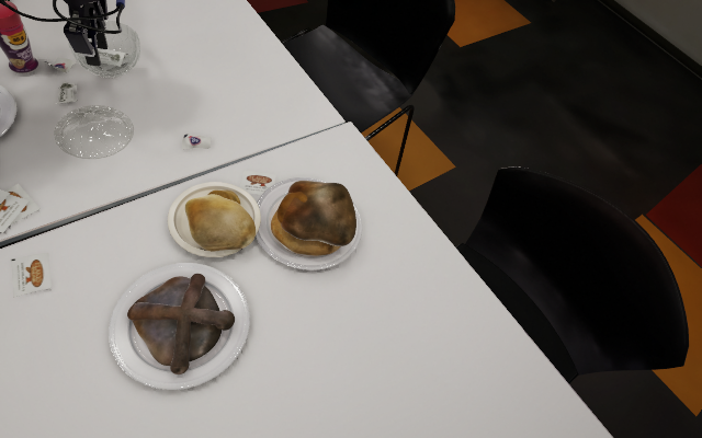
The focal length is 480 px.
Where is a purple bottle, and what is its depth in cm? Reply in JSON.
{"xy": [11, 47], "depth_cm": 83.6}
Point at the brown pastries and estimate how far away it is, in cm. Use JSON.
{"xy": [310, 212], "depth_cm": 73.4}
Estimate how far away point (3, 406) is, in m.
0.59
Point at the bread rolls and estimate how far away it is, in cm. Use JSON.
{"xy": [229, 223], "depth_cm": 72.0}
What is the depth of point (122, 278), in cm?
71.3
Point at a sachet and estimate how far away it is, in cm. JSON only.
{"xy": [261, 185], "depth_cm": 85.7}
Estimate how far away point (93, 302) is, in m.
0.69
